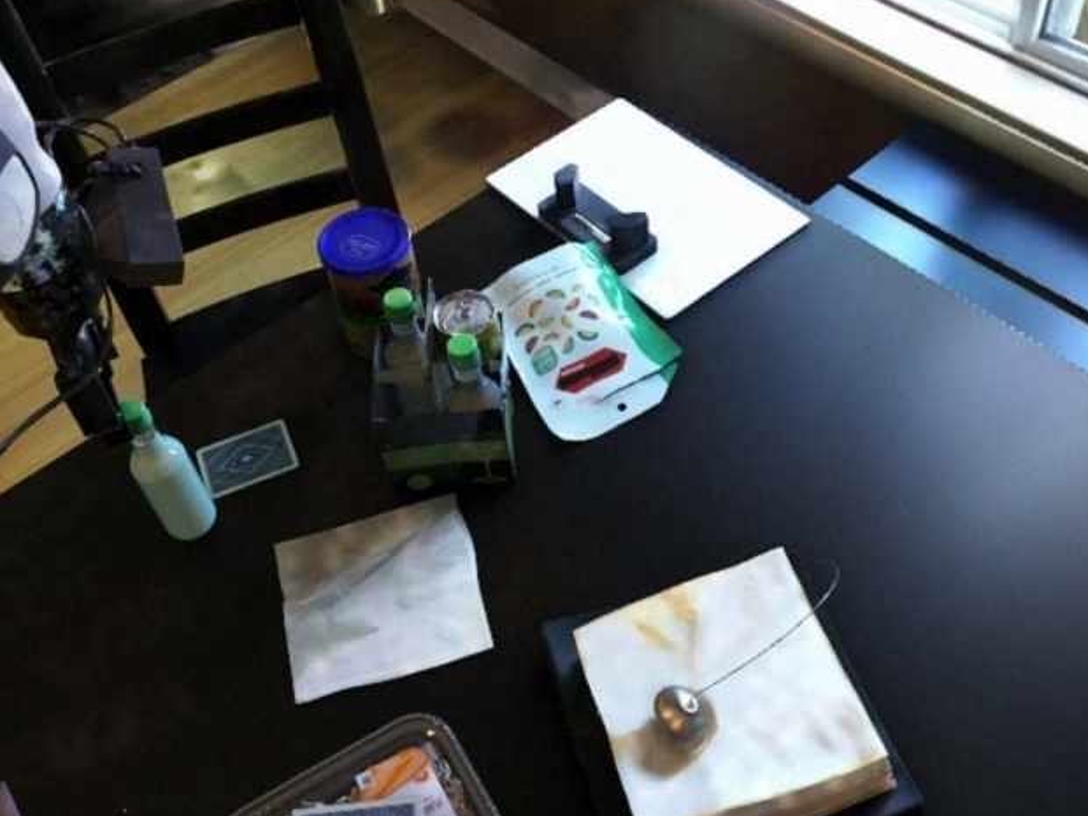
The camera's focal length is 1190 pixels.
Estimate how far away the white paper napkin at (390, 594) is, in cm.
100.0
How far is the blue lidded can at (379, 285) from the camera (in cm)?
114.8
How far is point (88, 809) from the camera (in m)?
0.923
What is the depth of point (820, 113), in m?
1.979
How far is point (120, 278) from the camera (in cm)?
80.4
